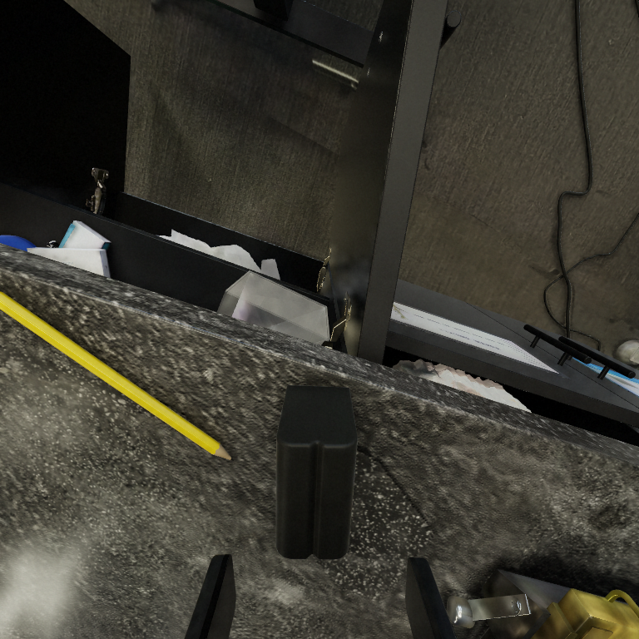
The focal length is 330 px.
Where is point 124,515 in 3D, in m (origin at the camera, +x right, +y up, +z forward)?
(-0.140, -0.141, 0.236)

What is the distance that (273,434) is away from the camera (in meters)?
0.21

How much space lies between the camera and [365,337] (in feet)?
0.78

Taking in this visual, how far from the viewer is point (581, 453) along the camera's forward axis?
0.722ft

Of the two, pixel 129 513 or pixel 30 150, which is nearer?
pixel 129 513

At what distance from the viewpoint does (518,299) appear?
1.07 m

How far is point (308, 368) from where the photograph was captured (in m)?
0.20

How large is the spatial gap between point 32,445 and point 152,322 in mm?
127

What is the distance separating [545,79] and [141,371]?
1.19 metres

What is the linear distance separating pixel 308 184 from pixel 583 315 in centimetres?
99.1

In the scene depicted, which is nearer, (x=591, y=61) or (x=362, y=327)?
(x=362, y=327)

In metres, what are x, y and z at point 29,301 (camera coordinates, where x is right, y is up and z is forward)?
(-0.165, 0.010, 0.187)

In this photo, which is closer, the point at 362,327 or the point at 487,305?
the point at 362,327

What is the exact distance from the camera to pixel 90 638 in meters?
0.28

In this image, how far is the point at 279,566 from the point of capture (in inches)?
9.92

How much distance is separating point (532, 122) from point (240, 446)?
113.7cm

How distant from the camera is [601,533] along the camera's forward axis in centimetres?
24.2

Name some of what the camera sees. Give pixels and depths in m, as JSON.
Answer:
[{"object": "dark grey block", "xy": [304, 495], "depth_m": 0.156}, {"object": "yellow pencil", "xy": [167, 414], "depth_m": 0.202}, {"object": "black power cord", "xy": [586, 135], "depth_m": 0.913}]
